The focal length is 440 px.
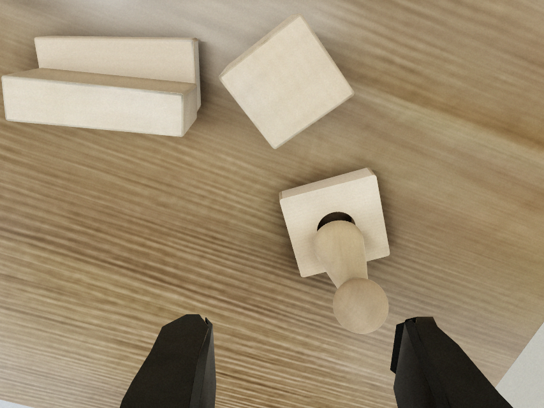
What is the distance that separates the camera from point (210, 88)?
0.192 meters

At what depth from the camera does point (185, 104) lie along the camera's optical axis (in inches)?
6.14

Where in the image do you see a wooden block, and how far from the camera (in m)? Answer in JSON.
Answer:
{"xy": [171, 105], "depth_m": 0.152}

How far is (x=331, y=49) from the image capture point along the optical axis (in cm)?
18.8

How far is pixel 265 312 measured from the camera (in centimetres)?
23.8

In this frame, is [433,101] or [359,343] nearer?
[433,101]

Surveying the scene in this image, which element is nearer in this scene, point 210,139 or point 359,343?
point 210,139

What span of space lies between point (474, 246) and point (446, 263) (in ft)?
0.053

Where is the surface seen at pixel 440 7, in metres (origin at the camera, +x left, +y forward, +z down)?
(-0.069, 0.183, -0.081)

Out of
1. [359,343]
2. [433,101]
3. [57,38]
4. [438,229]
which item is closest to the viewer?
[57,38]

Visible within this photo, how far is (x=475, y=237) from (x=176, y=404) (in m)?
0.181

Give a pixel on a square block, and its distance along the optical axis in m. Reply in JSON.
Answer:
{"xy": [344, 196], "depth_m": 0.202}

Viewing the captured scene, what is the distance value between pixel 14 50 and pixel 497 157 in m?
0.218

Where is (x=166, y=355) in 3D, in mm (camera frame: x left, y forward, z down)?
(25, 106, 36)

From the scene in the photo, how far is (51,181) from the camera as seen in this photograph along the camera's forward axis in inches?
8.12

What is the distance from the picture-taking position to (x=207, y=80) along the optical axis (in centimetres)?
19.1

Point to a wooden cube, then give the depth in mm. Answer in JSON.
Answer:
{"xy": [297, 60], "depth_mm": 132}

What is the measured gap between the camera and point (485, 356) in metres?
0.254

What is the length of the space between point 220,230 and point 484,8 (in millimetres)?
151

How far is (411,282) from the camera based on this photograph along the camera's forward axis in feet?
0.766
